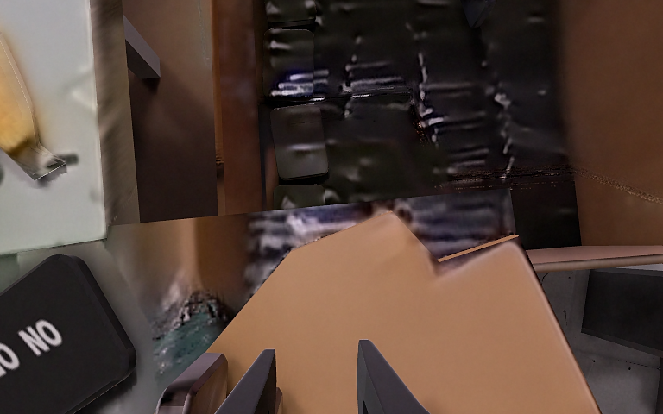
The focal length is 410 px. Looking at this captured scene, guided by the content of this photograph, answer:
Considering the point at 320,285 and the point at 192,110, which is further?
the point at 192,110

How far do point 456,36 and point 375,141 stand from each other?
0.175m

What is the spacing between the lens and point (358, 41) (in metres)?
0.515

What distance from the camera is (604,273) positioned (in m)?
0.699

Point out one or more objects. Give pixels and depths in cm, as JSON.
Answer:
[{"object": "dark rounded rectangular block", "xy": [290, 78], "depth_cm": 49.4}]

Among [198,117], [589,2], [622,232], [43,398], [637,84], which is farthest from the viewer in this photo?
[198,117]

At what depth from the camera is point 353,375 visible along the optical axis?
0.617 ft

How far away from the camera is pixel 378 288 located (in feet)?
0.632

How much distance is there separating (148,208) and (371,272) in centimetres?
89.2

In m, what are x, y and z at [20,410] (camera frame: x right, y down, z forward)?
(-0.135, 0.088, 0.176)

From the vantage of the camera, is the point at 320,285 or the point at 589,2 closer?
the point at 320,285

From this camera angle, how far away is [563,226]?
0.500 metres

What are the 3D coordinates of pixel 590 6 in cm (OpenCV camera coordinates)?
(29.8, -23.1, 46.6)

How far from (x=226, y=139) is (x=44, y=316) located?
0.527ft

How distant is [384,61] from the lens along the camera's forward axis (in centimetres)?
51.4

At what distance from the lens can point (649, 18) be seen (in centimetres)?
38.8

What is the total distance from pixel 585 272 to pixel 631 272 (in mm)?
94

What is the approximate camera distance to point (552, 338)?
0.193 m
